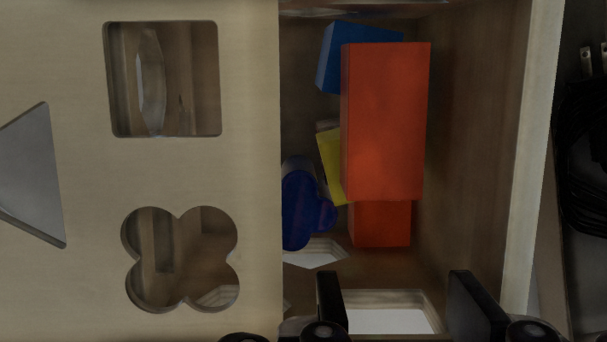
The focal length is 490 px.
**Question:** fingers to the black power cable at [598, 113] how far
Reply in plain English.
**Answer:** Straight-line range from the fingertips to the black power cable: 16.1 centimetres.

**Question:** The surface at [113, 88] is on the left or the right of the end effector? Answer in a sentence.
**Answer:** To line up with the surface at [113, 88], the gripper must shift left.

**Question:** How far forward must the end effector still travel before its fingertips draw even with the red block at [367, 112]? Answer in a sentence.
**Answer:** The red block at [367, 112] lies ahead of the gripper tips, along the gripper axis, by 2.9 centimetres.

**Question:** Calculate the end-effector-frame translation, excluding approach, that aligns the gripper with the red block at [367, 112]. Answer in a sentence.
**Answer:** The end effector points straight at the red block at [367, 112] after shifting 0.6 centimetres left and 5.9 centimetres up.

